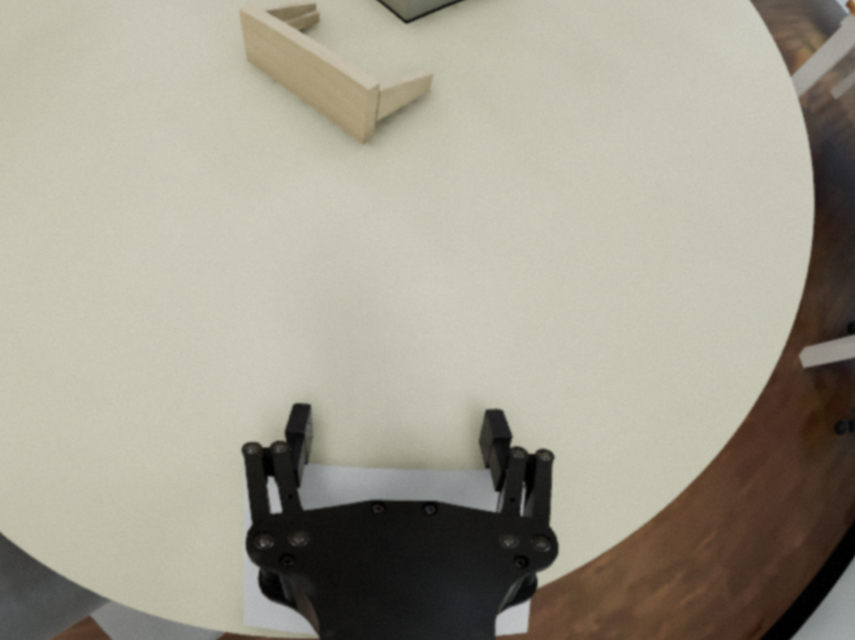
### Compute the x-y correction (end-effector frame, no approach) needed to point the gripper at the small wooden holder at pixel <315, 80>. Give it in mm. Just the number. Positive means right and up.
(-42, 135)

### Say the move that gets the fingers lined up with the spot at pixel <616, 423>. Give it in mm. Just the number. Count right and up as positive.
(112, -22)

